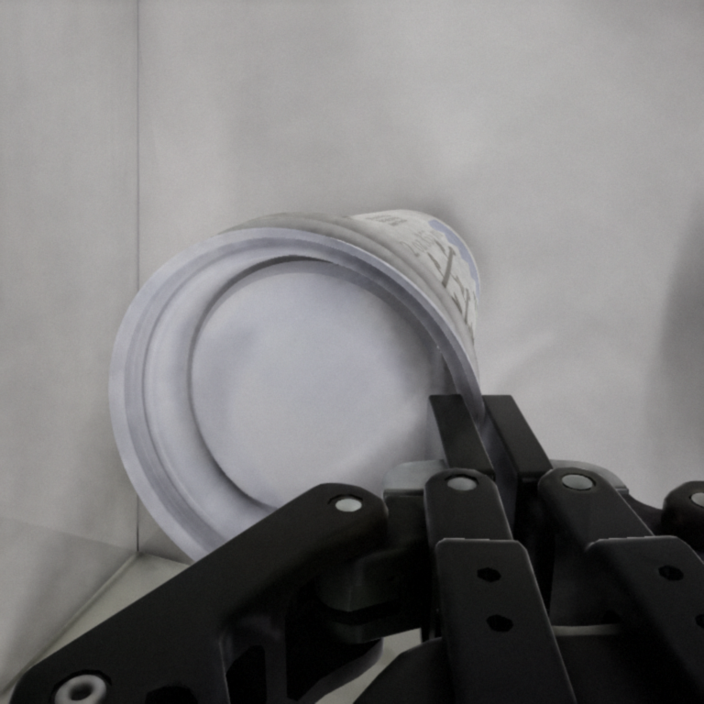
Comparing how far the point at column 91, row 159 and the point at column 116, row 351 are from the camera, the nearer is the point at column 116, row 351.
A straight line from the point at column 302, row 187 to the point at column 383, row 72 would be 5.4 cm long.
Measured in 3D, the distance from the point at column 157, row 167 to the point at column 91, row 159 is 3.5 cm.
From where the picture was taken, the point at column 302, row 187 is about 31.5 cm away.
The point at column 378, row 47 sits 29.0 cm from the camera.
